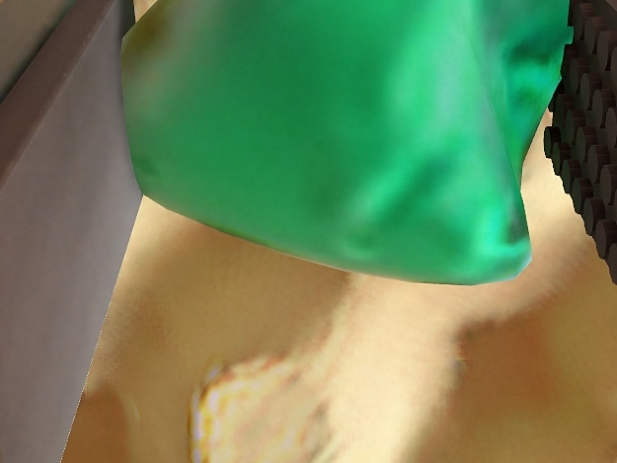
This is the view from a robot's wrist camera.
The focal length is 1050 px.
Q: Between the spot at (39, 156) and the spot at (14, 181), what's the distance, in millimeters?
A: 6 mm
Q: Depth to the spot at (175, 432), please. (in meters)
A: 0.146 m
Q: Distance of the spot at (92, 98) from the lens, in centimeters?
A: 7.7 cm
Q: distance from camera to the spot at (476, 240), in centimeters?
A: 8.7 cm
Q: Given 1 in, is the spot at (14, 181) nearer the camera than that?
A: no
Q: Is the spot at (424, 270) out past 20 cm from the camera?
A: no
